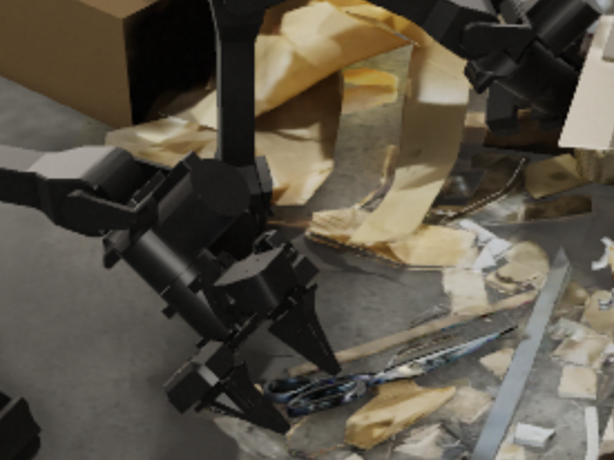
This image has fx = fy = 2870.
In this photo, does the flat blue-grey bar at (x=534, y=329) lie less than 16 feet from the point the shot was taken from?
yes

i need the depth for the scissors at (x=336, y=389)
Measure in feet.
It's about 10 feet away.

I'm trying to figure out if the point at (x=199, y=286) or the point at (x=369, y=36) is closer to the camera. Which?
I'd say the point at (x=199, y=286).

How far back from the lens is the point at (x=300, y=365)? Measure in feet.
Roughly 10 feet.

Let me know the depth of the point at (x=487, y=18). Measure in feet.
I'd say 10 feet.

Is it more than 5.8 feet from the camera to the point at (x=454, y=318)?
yes

